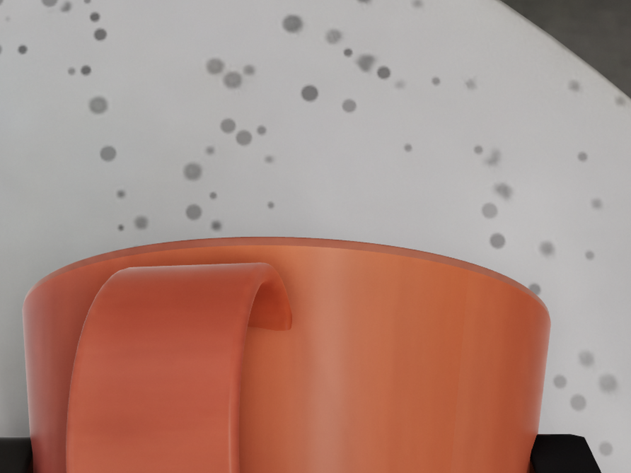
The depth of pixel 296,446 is 8 cm.
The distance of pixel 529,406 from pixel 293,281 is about 3 cm.
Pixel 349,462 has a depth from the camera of 8 cm.
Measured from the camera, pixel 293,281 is 9 cm away.
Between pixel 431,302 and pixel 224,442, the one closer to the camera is pixel 224,442.
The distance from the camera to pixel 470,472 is 9 cm.
